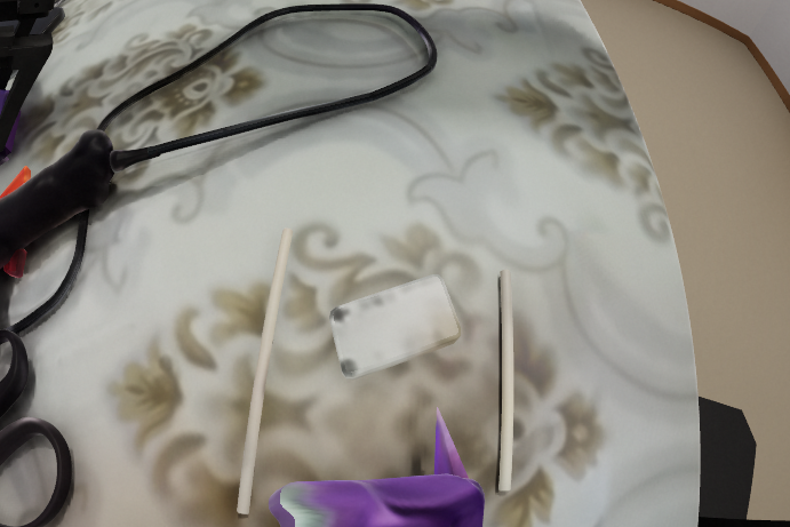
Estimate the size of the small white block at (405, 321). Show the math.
True span ≈ 4.1 cm
Endpoints: (336, 346), (452, 305)
Span in the image = √((452 - 336)² + (346 - 305)²) = 123 px
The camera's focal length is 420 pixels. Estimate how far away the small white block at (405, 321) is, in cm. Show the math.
Depth = focal length · true span / span in the image = 420 · 4.1 / 123 = 14.0 cm
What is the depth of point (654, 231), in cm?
16.2
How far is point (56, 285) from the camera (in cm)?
15.4
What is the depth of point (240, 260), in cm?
15.6
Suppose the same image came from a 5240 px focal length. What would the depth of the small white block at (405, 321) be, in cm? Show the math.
Depth = focal length · true span / span in the image = 5240 · 4.1 / 123 = 174.7 cm
